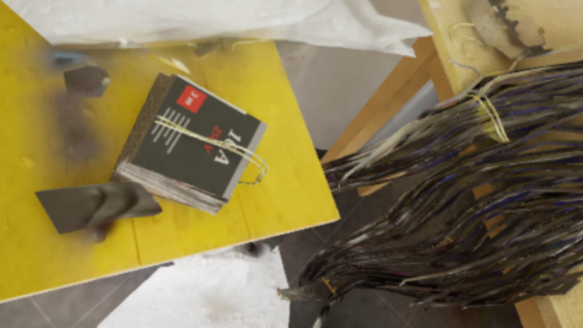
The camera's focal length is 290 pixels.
Question: How far does the camera sit from the dark wavy strip located at <77, 204>?
Options: 12.3 inches | 5.6 inches
Answer: 12.3 inches

Question: Okay, and how long is the dark wavy strip located at <77, 204>?
Options: 3.0 inches | 10.3 inches | 4.5 inches | 6.8 inches
Answer: 4.5 inches

Question: how far is the ragged dark curled strip located at <500, 25> from the dark wavy strip located at <77, 204> in real life
Options: 32.2 inches | 21.7 inches
Answer: 21.7 inches

